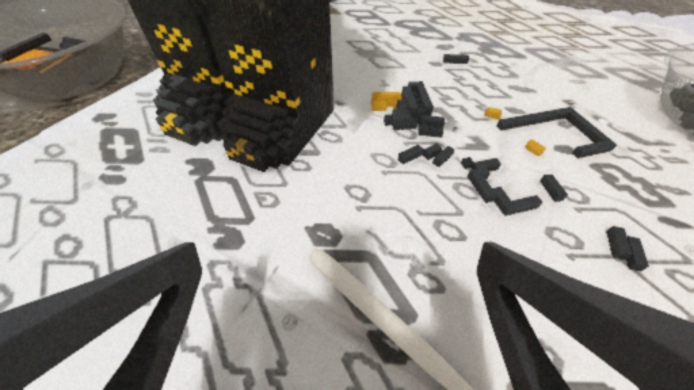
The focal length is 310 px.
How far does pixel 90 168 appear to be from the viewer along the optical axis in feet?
0.857

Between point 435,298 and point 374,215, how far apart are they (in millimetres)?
71

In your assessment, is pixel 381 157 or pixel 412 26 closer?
pixel 381 157

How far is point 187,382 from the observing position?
163mm

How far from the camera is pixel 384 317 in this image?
174 mm

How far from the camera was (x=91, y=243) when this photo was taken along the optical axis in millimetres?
216

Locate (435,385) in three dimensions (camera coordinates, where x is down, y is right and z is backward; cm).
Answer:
(9.9, 4.6, -16.2)

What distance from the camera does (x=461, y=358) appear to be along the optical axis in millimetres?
170

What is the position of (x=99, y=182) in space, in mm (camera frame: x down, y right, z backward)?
(-10, -200, -252)

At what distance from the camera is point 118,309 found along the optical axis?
7.3 cm

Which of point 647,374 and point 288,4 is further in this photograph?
point 288,4

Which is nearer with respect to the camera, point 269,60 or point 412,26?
point 269,60

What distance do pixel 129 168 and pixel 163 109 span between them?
0.058m

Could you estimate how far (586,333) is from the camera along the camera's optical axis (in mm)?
63

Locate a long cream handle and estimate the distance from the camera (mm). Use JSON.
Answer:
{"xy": [391, 320], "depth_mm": 173}

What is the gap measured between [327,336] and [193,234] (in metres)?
0.119

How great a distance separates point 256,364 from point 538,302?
147mm

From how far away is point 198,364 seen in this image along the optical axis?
16.8cm
